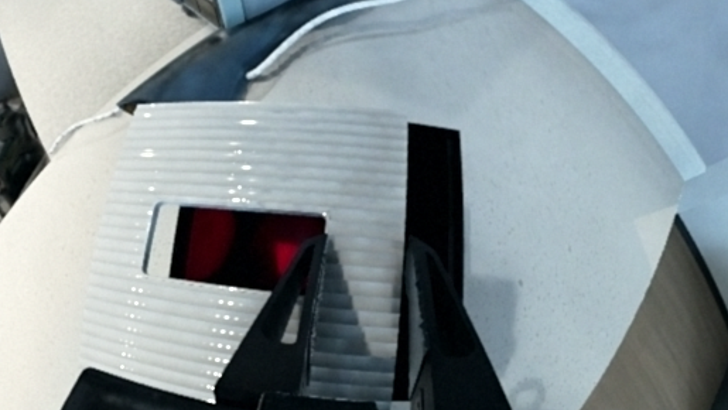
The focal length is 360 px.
Operator: How far do the fingertips need to slide left or right to match up with the white cable at 274,54? Report lengths in mm.
Robot: left by 93
Operator: How far ahead of the fingertips is the white cable at 274,54, measured along the gripper's pointing direction? Report lengths in mm.
Robot: 258
